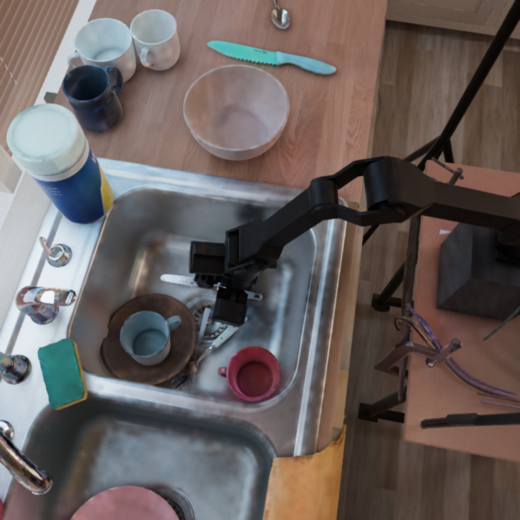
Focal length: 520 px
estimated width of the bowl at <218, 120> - 19.6cm
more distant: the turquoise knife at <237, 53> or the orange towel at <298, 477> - The turquoise knife
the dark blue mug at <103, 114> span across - 9.6cm
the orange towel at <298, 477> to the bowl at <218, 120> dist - 66.8cm
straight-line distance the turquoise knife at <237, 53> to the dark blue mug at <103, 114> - 31.8cm
